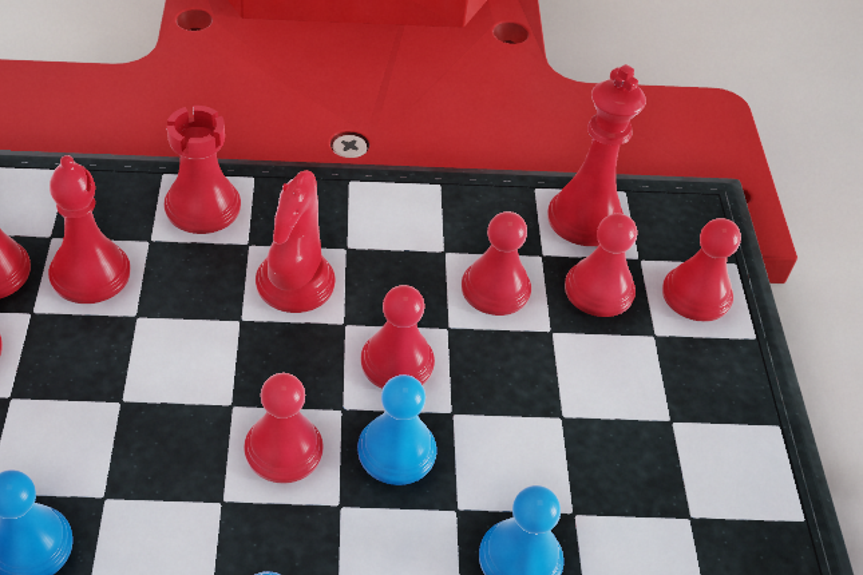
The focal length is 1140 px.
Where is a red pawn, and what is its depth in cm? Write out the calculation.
Location: (269, 453)
Endpoints: (258, 420), (322, 441)
Size in pixels = sqrt((322 - 258)**2 + (441 - 420)**2) = 67 px
Actual size ~ 1.3 cm
Distance = focal length * actual size / size in pixels = 1140 * 1.3 / 67 = 22.1 cm
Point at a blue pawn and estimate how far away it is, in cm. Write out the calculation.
Location: (398, 447)
Endpoints: (375, 418), (436, 448)
Size in pixels = sqrt((436 - 375)**2 + (448 - 418)**2) = 68 px
Actual size ~ 1.3 cm
Distance = focal length * actual size / size in pixels = 1140 * 1.3 / 68 = 21.8 cm
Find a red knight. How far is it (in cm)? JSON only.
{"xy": [297, 257], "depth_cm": 23.0}
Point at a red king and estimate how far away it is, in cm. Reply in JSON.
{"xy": [570, 222], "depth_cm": 25.3}
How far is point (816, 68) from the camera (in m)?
0.33
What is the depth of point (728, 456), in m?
0.22
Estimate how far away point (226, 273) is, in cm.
24.6
